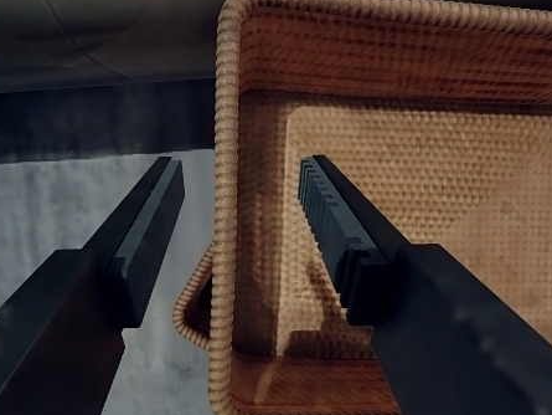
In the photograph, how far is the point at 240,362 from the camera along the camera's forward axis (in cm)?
28.3

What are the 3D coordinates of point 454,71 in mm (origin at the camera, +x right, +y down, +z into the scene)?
(148, -112, 305)

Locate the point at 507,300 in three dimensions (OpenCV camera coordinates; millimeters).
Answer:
(232, 97, 343)

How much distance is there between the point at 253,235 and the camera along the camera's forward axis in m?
0.320

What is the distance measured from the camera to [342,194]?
0.230 ft

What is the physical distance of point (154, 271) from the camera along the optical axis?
57 mm

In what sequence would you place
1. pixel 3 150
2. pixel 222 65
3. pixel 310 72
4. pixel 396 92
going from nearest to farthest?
pixel 222 65 < pixel 310 72 < pixel 396 92 < pixel 3 150

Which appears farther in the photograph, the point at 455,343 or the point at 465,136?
the point at 465,136

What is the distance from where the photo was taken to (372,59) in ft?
0.938

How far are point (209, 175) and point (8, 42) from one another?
0.255m

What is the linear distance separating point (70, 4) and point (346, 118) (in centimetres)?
25.1

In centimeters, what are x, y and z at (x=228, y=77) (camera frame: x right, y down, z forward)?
(-3.1, -7.9, 20.7)

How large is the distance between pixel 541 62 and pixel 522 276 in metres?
0.196

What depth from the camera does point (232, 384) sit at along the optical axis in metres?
0.233

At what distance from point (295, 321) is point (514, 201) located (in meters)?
0.252

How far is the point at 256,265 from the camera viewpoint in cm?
31.7

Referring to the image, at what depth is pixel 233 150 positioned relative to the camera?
0.206 metres

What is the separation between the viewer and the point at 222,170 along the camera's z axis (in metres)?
0.202

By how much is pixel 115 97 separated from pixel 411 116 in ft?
1.258

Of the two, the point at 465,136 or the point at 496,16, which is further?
the point at 465,136

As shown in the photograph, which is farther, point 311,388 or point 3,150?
point 3,150

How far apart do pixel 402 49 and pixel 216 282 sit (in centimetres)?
22.8

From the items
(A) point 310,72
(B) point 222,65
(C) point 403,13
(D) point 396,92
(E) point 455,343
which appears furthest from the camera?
(D) point 396,92
